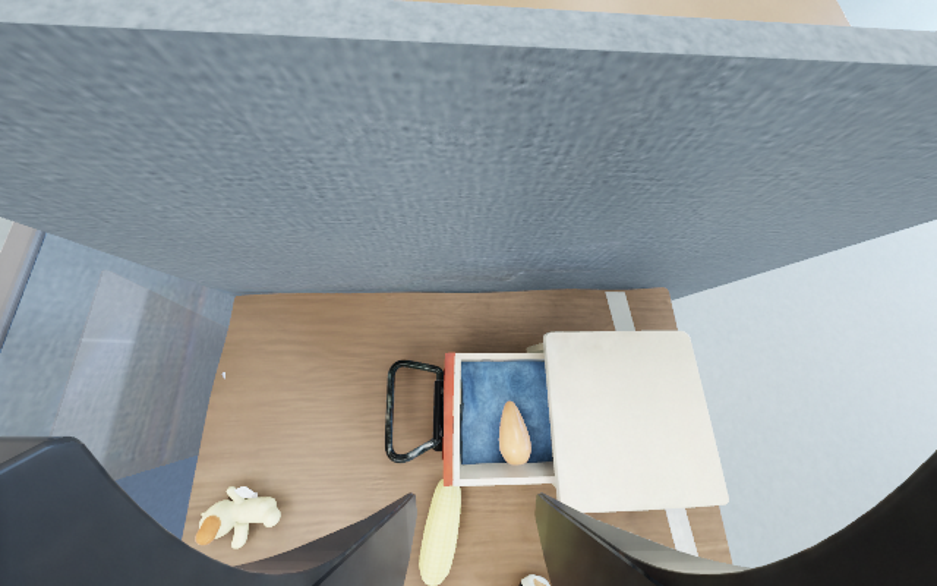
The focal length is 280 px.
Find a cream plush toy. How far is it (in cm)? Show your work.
Pixel: (226, 520)
Opposite edges: (222, 501), (247, 539)
Size in pixels = sqrt((247 - 222)^2 + (539 - 501)^2) = 45 px
True size: about 4.6 cm
Distance = focal length * true size / size in pixels = 280 * 4.6 / 45 = 28.6 cm
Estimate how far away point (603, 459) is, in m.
0.246
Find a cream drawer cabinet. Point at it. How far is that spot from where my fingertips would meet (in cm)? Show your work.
Where the fingertips would meet: pixel (475, 502), depth: about 10.7 cm
Cream drawer cabinet: pixel (640, 438), depth: about 25.2 cm
Forward = object depth - fingertip depth = 25.2 - 10.7 = 14.5 cm
Right of the fingertips: about 15.2 cm
Down from the fingertips: about 5.0 cm
Distance = sqrt(forward^2 + right^2 + down^2) = sqrt(14.5^2 + 15.2^2 + 5.0^2) = 21.6 cm
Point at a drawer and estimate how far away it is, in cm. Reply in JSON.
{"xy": [450, 394], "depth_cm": 26.6}
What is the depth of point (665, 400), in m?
0.263
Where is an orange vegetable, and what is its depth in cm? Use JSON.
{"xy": [510, 427], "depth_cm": 27.2}
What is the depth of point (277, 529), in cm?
30.1
